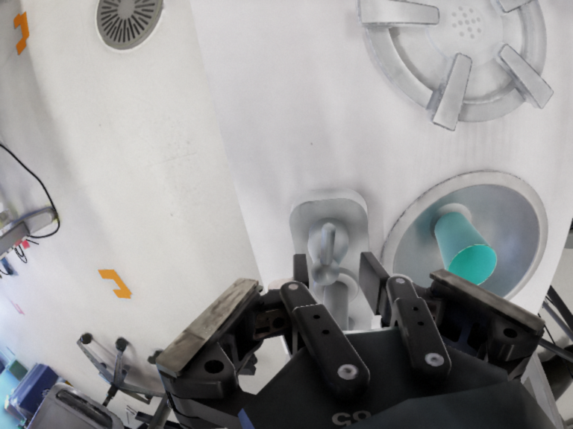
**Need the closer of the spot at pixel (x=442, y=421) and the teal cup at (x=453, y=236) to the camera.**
spot at pixel (x=442, y=421)

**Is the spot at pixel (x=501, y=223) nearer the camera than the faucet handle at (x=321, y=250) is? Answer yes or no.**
No.

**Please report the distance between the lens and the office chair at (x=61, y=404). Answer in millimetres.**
908

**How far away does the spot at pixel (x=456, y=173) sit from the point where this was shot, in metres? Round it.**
0.19

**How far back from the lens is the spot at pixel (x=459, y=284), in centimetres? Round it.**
11

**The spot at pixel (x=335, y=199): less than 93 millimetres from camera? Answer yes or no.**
No.

